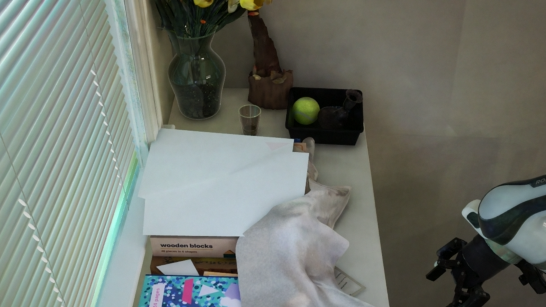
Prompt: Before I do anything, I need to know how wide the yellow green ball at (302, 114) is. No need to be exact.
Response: Probably around 6 centimetres.

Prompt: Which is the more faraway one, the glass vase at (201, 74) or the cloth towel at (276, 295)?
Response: The farther one is the glass vase.

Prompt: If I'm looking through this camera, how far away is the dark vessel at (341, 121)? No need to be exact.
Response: Somewhere near 139 centimetres.

